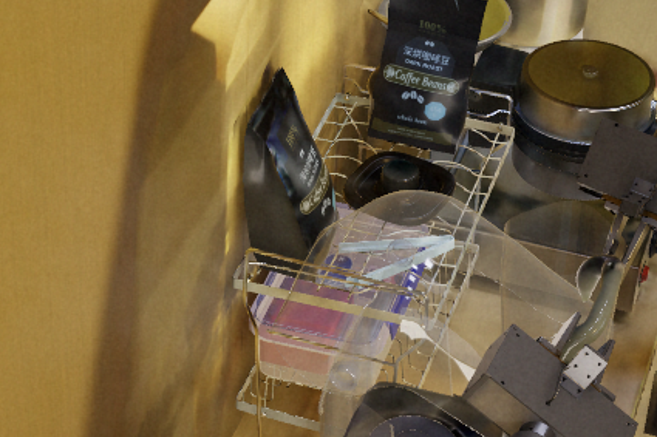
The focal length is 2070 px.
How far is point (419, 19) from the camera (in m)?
2.551
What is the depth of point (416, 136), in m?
2.600
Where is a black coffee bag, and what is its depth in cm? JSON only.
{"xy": [436, 60], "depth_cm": 256.2}
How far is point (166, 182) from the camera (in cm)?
210.1
